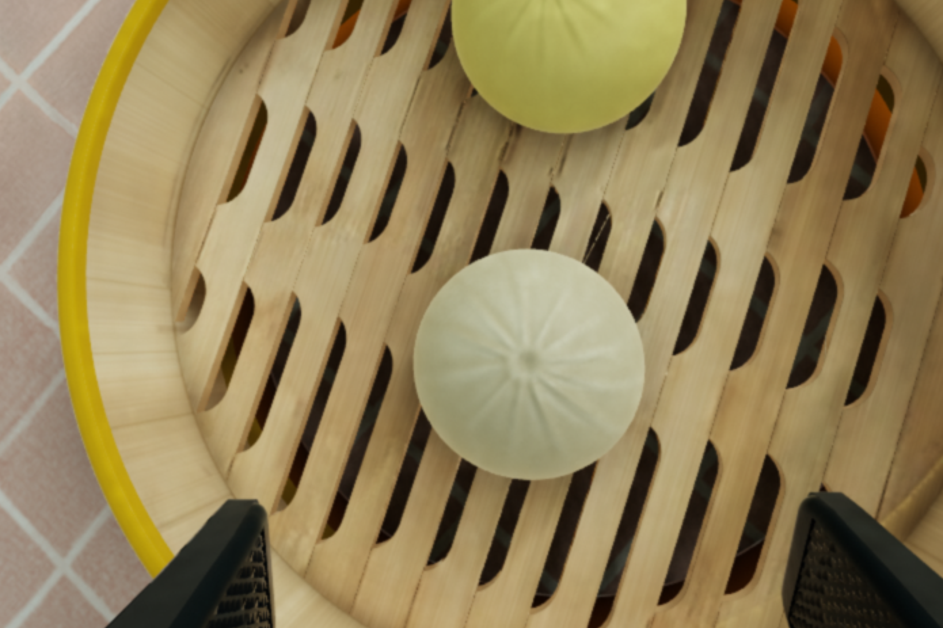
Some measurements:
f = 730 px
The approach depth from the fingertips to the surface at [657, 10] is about 0.09 metres.
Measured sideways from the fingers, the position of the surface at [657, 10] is 0.03 metres to the right.
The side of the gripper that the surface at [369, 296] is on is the left.
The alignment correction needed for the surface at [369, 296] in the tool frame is 0.04 metres to the left and 0.01 metres down.
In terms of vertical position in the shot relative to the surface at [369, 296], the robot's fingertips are further down.
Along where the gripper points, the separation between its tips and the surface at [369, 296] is 0.10 metres.
